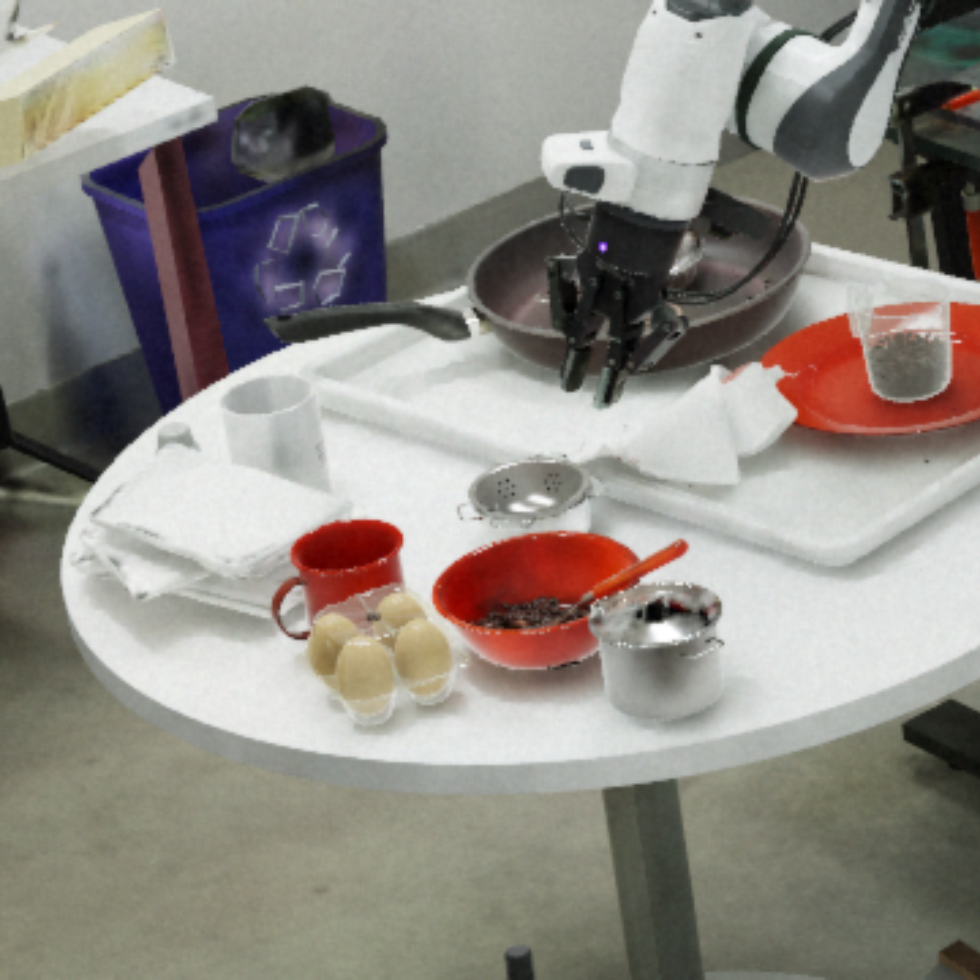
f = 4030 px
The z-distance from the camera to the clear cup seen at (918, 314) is eleven feet.
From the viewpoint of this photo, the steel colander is eleven feet away.
